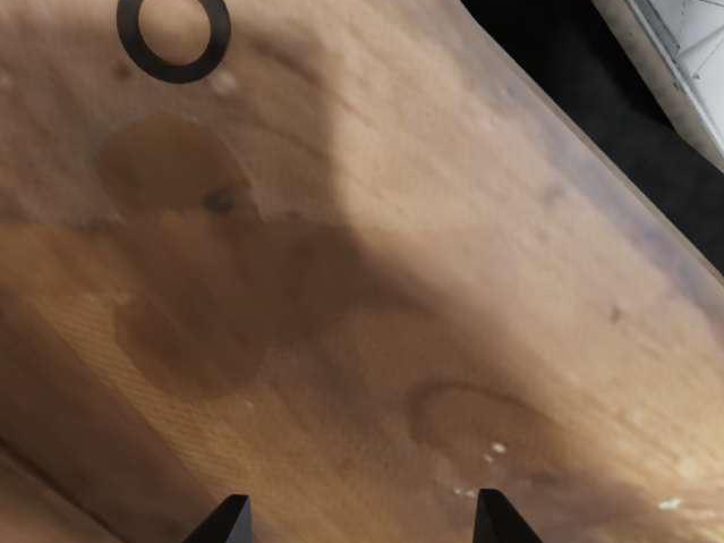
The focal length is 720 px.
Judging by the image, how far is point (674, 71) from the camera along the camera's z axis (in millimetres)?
614

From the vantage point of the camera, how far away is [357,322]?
6.03 inches

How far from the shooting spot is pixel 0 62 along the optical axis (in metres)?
0.135

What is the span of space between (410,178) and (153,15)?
2.15 inches

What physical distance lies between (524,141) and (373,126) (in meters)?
0.028

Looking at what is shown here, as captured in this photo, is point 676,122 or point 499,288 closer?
point 499,288

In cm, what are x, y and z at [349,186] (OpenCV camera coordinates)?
(-0.2, -1.6, 14.0)

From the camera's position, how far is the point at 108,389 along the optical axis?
166 mm

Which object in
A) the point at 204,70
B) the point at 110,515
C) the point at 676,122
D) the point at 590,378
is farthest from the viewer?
the point at 676,122

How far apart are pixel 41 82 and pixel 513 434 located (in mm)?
121

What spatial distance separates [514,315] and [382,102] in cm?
5.2

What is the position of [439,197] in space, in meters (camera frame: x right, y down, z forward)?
(0.015, -0.014, 0.140)

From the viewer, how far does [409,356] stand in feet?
0.512

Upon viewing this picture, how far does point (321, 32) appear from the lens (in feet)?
0.419

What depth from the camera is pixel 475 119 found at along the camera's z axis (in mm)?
132

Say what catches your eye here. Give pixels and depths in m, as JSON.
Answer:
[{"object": "black washer", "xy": [164, 68], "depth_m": 0.130}]

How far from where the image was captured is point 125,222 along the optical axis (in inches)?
5.79

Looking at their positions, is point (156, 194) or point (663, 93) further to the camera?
point (663, 93)
